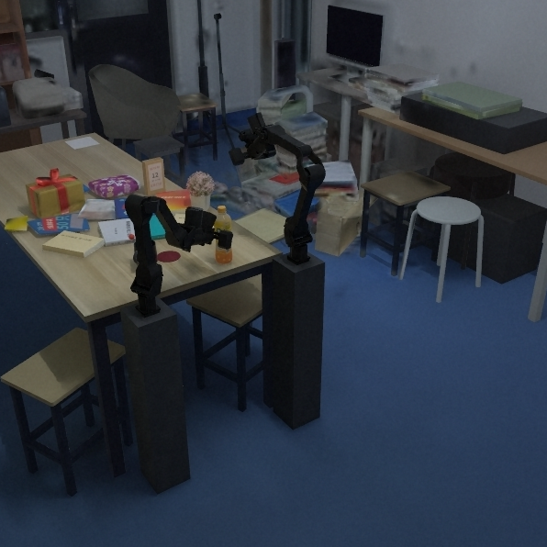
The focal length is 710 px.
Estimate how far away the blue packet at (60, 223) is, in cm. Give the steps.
Real size ≈ 22.1 cm
Edges: (32, 228), (87, 220)
Apparent size = √((87 - 32)² + (228 - 220)²) = 56 px
Depth = focal length · real size / apparent size = 710 · 22.1 / 56 = 280.2 cm
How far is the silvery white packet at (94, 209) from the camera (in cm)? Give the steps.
Real size ≈ 13.8 cm
Edges: (81, 209), (114, 209)
Apparent size = 114 - 81 = 33 px
Depth = focal length · real size / apparent size = 710 · 13.8 / 33 = 296.9 cm
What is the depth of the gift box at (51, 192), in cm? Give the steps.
Real size ≈ 24.4 cm
Edges: (27, 197), (83, 186)
Apparent size = √((83 - 27)² + (197 - 186)²) = 57 px
Depth = focal length · real size / apparent size = 710 · 24.4 / 57 = 303.9 cm
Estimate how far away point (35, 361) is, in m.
2.580
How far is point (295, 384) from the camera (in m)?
2.789
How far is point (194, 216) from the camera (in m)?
2.385
